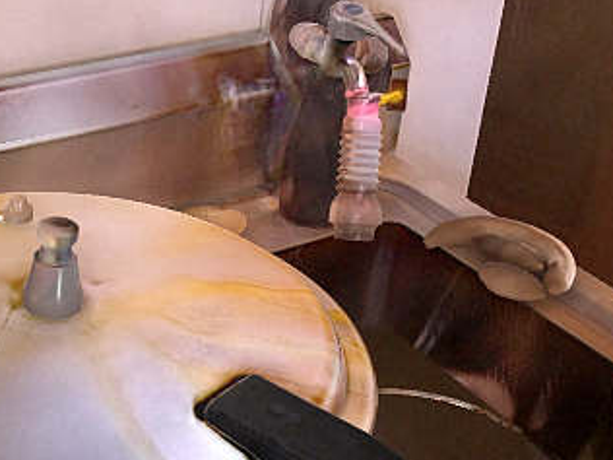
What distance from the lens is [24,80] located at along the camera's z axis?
1.223m

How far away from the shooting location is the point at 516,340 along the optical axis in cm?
129.7

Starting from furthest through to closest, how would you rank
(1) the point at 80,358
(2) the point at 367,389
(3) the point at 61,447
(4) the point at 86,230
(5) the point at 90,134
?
(5) the point at 90,134
(4) the point at 86,230
(2) the point at 367,389
(1) the point at 80,358
(3) the point at 61,447

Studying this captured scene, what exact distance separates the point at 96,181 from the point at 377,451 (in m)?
0.613

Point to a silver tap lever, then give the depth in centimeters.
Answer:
[357,22], 115.3 centimeters

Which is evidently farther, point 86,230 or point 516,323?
point 516,323

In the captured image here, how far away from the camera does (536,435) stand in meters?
1.305

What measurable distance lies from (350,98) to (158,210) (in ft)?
1.053

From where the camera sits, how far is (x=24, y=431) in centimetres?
68.8

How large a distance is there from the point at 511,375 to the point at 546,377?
40 mm

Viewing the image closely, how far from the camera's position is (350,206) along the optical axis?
1.163 meters

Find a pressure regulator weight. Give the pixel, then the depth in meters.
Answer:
[57, 235], 0.736 meters

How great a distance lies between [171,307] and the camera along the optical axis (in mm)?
779

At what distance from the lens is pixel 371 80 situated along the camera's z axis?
1.347 meters

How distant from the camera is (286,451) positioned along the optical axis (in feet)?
2.275

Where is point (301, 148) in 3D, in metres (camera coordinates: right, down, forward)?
(-0.004, -0.068, 1.352)

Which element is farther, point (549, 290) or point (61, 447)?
point (549, 290)

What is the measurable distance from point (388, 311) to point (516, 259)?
0.155 meters

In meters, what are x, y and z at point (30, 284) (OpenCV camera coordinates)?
(-0.129, 0.025, 0.751)
